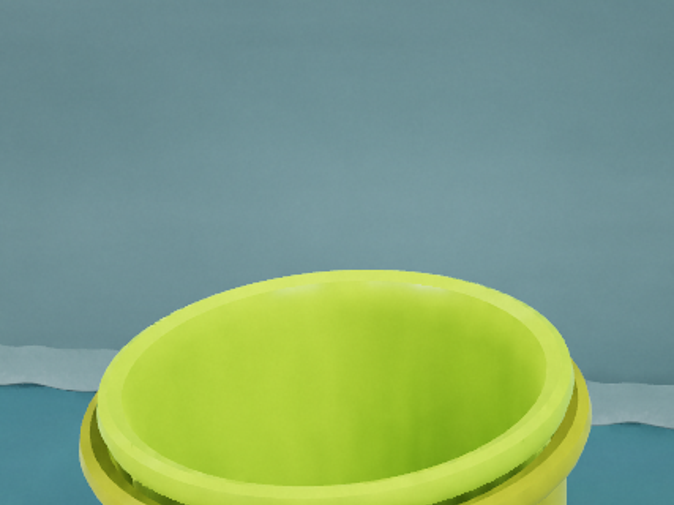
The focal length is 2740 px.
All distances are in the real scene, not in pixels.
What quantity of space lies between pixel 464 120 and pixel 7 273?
112 mm

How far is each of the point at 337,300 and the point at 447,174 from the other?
0.432 feet

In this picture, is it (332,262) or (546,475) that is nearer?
(546,475)

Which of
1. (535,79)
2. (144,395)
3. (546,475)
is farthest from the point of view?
(535,79)

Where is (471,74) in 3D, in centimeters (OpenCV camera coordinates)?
(3.0, -3.9, 60.8)

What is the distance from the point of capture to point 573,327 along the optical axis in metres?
0.596

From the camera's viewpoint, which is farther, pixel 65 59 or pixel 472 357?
pixel 65 59

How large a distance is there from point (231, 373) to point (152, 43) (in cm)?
15.9

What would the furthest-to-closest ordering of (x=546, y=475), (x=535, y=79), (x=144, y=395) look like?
1. (x=535, y=79)
2. (x=144, y=395)
3. (x=546, y=475)

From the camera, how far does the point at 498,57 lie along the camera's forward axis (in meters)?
0.605

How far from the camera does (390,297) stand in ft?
1.579

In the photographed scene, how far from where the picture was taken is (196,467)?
481 mm

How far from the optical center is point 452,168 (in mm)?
609

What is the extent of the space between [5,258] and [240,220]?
5.6 centimetres

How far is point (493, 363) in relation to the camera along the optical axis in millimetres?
473

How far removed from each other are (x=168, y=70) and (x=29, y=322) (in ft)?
0.216

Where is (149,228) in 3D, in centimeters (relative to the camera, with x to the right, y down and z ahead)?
(-4.3, -0.6, 62.4)

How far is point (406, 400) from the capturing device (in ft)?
1.601

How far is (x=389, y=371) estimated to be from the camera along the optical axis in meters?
0.487

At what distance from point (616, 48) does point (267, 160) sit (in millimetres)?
83

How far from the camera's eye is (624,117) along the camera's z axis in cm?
59.9

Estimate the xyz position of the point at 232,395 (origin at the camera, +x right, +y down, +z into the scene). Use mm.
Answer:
(-18, 25, 483)

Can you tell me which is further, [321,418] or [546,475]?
[321,418]
